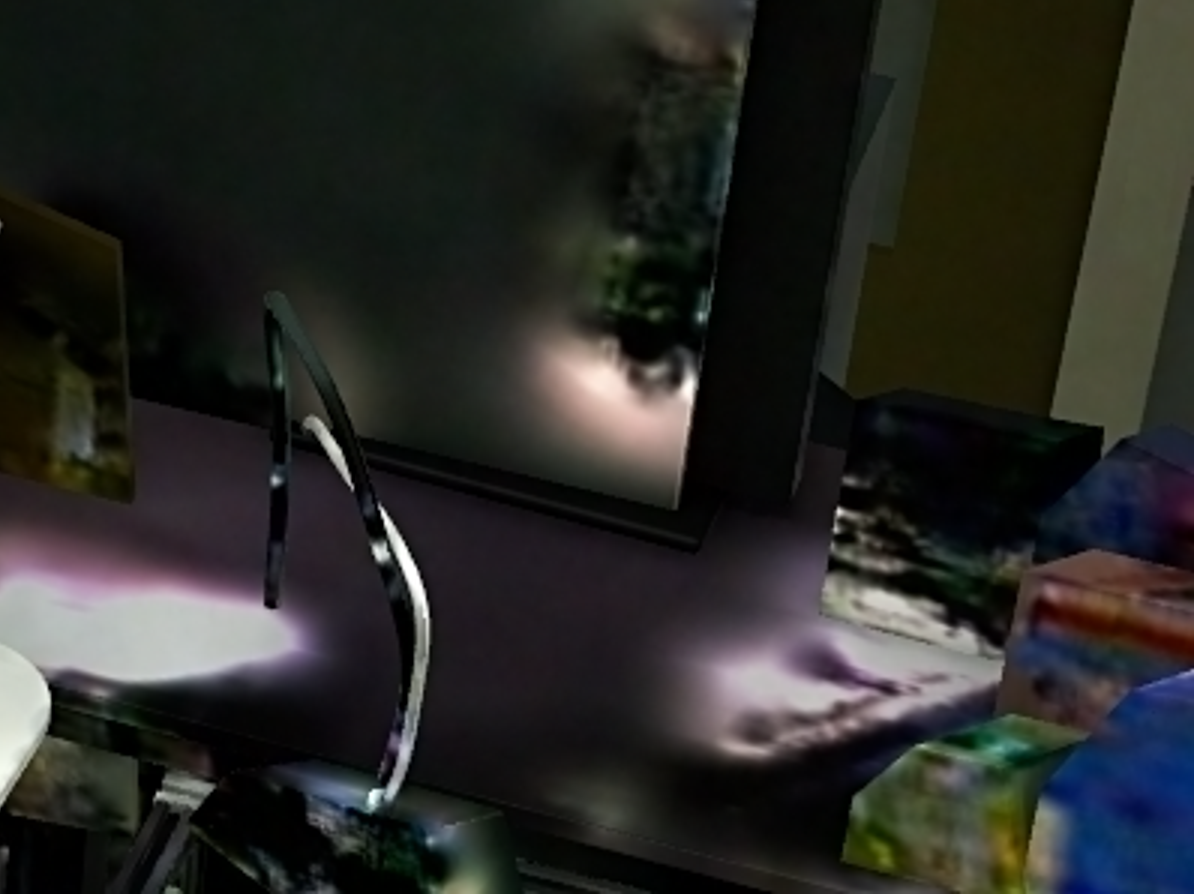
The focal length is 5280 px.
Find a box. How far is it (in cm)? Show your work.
Position in the image: (952, 553)
Edges: (837, 501), (1034, 541)
Apparent size = √((1034 − 837)² + (541 − 501)²) = 201 px
Physical size ≈ 9.4 cm
Distance from the camera = focal length × physical size ÷ apparent size = 5280 × 9.4 ÷ 201 = 246.9 cm
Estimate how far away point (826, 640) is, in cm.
249.0
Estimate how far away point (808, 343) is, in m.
2.498
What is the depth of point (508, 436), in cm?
255.5
